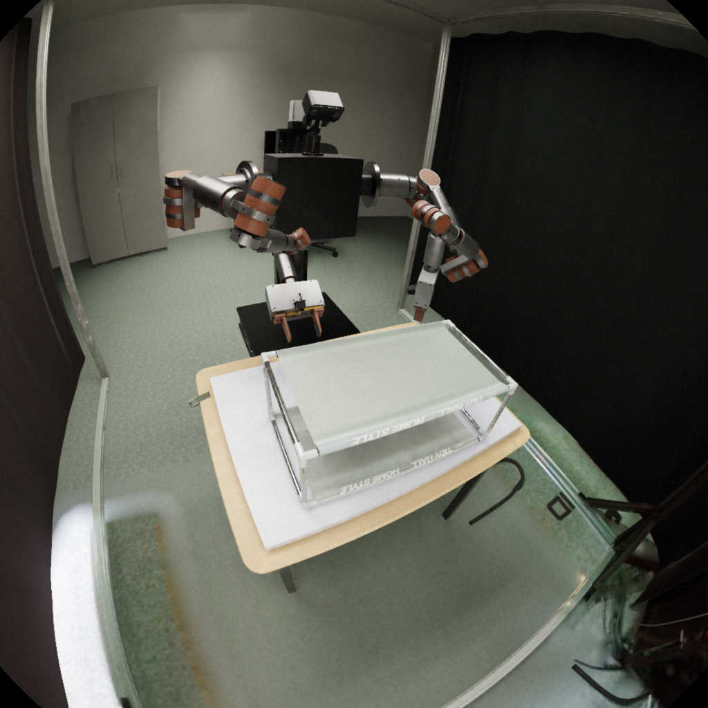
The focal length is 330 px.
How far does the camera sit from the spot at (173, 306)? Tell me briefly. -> That's 7.1 feet.
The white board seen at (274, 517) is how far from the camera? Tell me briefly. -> Looks like 1.8 feet.
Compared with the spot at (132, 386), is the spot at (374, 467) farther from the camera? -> No
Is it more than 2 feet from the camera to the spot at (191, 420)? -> Yes
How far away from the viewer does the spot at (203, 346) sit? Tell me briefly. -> Maybe 6.0 feet.
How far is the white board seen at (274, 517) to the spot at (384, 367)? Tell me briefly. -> Looks like 1.2 feet.
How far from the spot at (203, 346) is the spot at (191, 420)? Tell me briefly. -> It's about 1.9 feet.
